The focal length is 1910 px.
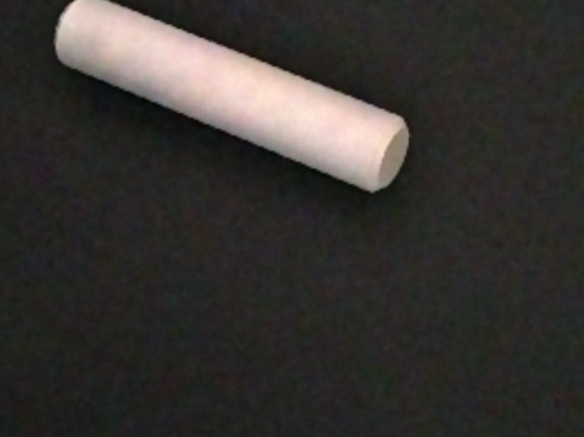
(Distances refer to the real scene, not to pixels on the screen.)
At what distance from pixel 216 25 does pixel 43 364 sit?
0.051 metres

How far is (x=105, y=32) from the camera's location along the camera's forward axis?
9.63 inches

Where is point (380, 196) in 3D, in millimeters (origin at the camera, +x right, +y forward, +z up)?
(11, 241, 3)

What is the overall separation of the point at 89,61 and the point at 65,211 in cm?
2.2

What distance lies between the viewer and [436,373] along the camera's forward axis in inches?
9.31

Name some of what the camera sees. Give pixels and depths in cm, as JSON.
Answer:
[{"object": "small white cylinder", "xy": [371, 145], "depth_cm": 23.1}]

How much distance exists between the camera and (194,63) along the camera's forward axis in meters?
0.240

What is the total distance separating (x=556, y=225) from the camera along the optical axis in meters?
0.233

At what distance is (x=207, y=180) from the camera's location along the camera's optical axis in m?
0.249

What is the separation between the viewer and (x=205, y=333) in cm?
24.8

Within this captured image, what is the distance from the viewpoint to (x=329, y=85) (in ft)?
0.802

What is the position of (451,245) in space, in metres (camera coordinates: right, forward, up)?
(0.020, 0.237, -0.003)

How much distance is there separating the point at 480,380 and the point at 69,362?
0.056 meters

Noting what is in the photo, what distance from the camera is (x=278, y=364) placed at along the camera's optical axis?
244 mm

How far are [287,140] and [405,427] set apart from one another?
3.8 centimetres
